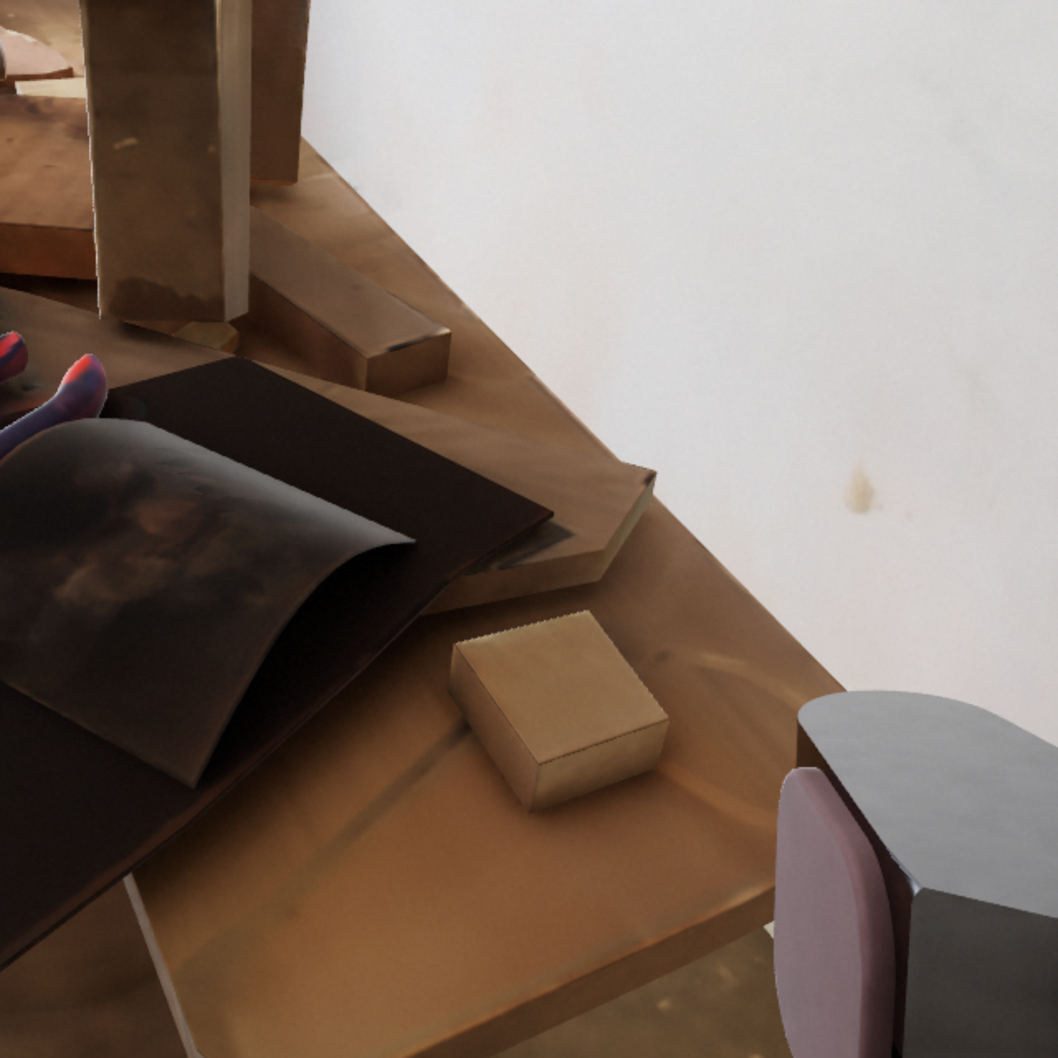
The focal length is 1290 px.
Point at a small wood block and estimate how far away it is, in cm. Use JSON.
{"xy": [556, 676], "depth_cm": 36.1}
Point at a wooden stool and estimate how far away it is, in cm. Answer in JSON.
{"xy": [187, 111], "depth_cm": 44.7}
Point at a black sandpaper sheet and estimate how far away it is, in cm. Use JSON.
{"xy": [123, 531], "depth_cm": 35.1}
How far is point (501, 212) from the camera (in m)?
1.557
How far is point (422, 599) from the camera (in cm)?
37.2
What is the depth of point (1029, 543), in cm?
96.5
